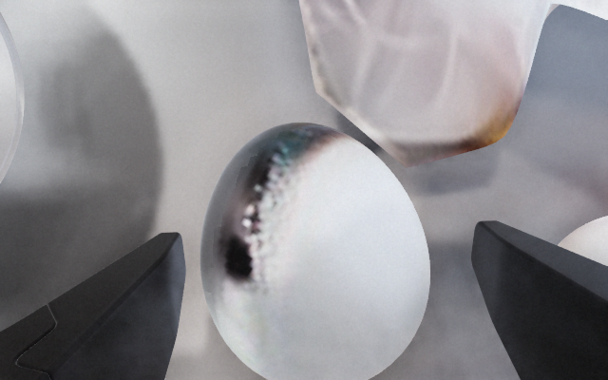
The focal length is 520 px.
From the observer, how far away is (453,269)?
14.0 centimetres

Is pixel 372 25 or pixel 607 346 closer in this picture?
pixel 607 346

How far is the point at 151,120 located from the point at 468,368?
0.11m

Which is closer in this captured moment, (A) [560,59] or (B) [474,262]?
(B) [474,262]

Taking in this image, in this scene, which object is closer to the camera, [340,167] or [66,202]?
[340,167]

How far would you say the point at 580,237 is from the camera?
0.12 meters

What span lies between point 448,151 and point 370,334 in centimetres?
4.2

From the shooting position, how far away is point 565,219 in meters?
0.14

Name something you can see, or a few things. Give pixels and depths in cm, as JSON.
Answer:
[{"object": "white egg", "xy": [308, 262], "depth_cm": 8.8}]

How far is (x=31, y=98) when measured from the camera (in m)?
0.13

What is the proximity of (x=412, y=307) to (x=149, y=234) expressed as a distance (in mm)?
70

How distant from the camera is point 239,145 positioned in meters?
0.13

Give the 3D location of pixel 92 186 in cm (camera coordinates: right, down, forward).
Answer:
(-5.3, -0.1, 13.0)

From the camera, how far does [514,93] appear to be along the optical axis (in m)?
0.10

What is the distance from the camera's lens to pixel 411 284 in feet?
0.31

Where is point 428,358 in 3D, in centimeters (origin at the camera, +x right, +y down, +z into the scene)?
(3.4, 4.5, 14.0)

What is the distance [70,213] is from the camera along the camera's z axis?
0.13 m

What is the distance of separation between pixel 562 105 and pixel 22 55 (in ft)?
0.47
